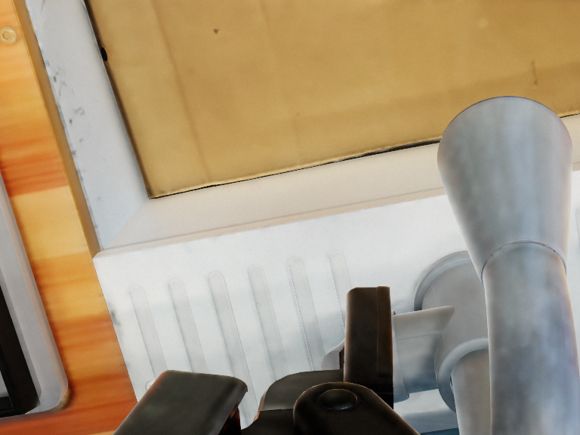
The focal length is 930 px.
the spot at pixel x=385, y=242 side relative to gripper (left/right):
left
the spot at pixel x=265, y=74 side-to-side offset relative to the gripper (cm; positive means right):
-9.1
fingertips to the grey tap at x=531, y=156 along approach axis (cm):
7.4
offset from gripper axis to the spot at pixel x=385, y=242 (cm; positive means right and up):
-3.0, -6.8
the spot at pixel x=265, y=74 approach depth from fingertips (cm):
31.6
